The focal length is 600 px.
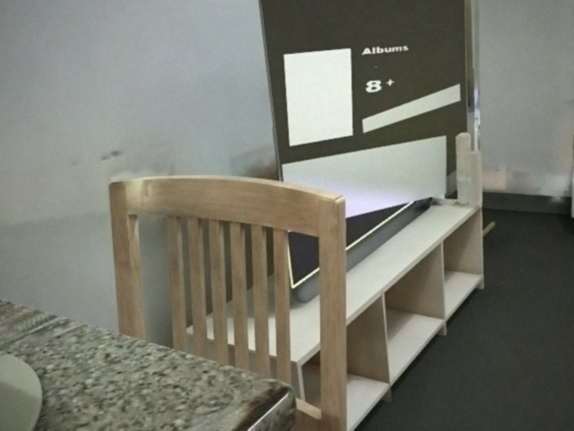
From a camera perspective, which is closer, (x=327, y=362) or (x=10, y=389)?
(x=10, y=389)

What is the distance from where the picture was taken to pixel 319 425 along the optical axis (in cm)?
86.2

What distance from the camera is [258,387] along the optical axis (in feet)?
1.747

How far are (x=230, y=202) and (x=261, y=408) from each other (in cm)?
46.6

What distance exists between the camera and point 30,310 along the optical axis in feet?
2.493

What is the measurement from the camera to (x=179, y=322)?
1.036 meters

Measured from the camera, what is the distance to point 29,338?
2.238 feet

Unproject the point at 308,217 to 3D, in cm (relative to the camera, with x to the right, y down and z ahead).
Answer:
(2.9, 0.3, 82.2)

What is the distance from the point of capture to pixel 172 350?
61.6 cm

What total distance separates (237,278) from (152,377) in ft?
1.272

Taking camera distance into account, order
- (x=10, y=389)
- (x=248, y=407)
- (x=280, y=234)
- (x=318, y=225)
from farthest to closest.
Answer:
(x=280, y=234)
(x=318, y=225)
(x=10, y=389)
(x=248, y=407)

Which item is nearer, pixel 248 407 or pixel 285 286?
pixel 248 407

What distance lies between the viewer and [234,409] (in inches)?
19.83

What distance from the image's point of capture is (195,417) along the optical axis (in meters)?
0.500

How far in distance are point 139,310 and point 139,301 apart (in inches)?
0.65

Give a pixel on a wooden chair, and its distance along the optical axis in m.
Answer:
(233,193), 0.919 m

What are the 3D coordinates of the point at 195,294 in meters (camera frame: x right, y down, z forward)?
(-0.156, 0.133, 1.009)

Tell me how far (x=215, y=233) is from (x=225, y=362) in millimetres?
220
